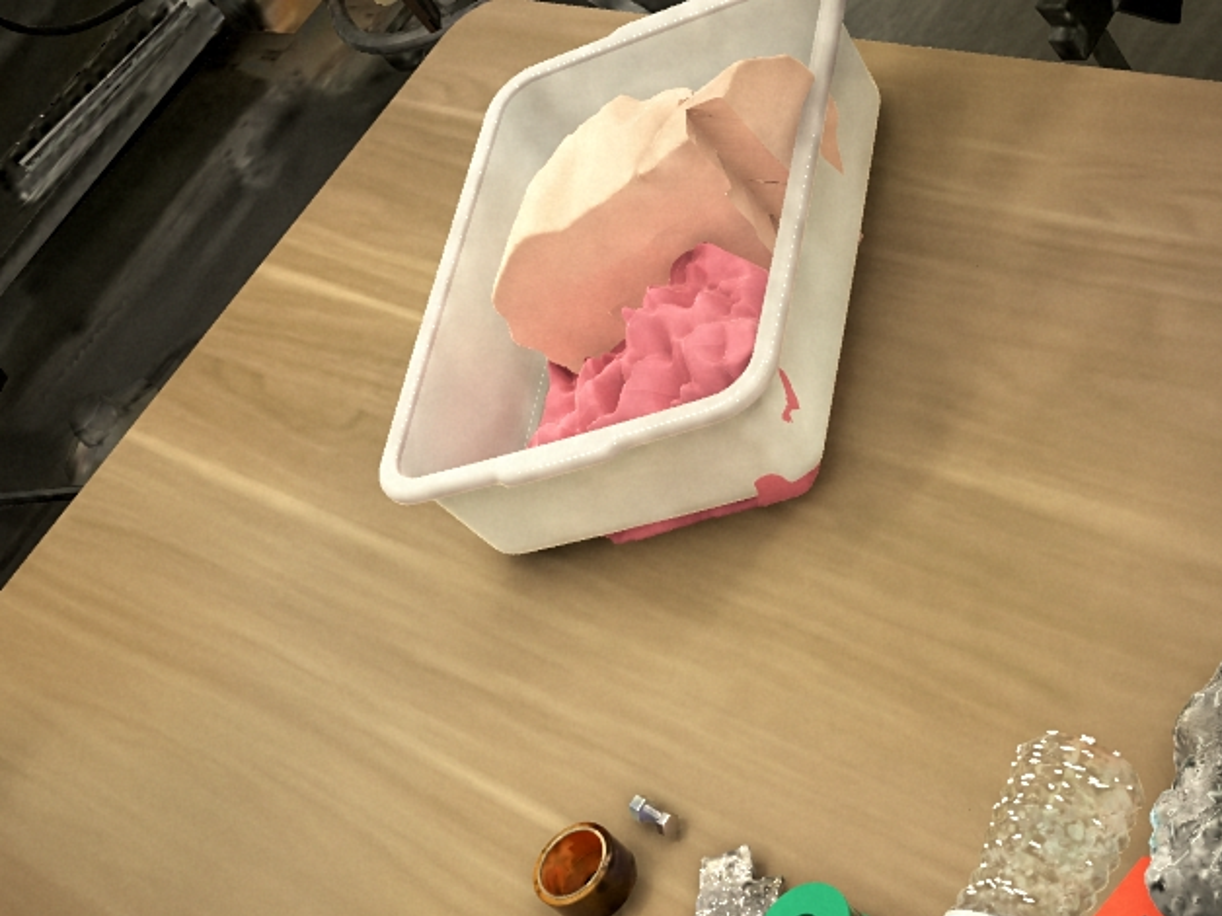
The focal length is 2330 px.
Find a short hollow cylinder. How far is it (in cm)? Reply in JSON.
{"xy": [609, 858], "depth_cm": 116.5}
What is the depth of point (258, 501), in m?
1.566
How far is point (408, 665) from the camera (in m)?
1.380
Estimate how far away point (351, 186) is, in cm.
174.7
